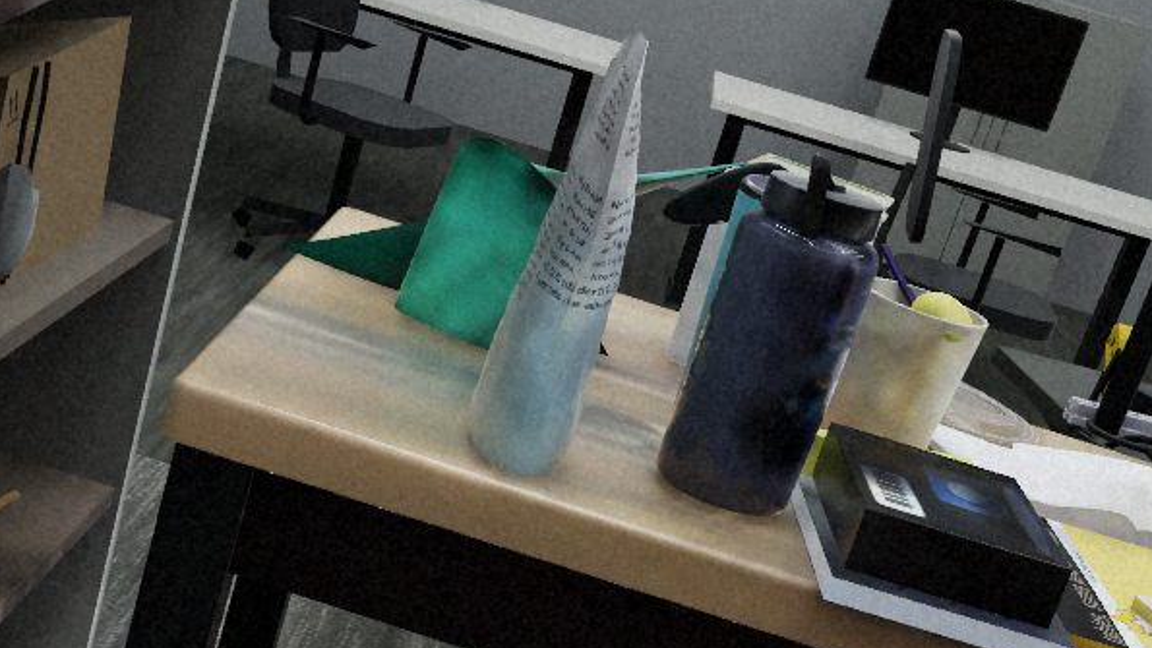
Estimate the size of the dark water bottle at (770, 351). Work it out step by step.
True size ≈ 17.6 cm
Endpoints: (716, 506), (811, 238)
Apparent size = √((811 − 716)² + (506 − 238)²) = 284 px
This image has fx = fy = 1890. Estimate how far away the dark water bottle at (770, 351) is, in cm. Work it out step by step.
Distance = focal length × true size / apparent size = 1890 × 17.6 / 284 = 117.1 cm
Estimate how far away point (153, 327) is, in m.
2.422
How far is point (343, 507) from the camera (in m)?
1.147
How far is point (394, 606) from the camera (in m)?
1.165
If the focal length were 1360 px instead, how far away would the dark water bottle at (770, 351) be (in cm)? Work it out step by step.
Distance = focal length × true size / apparent size = 1360 × 17.6 / 284 = 84.3 cm
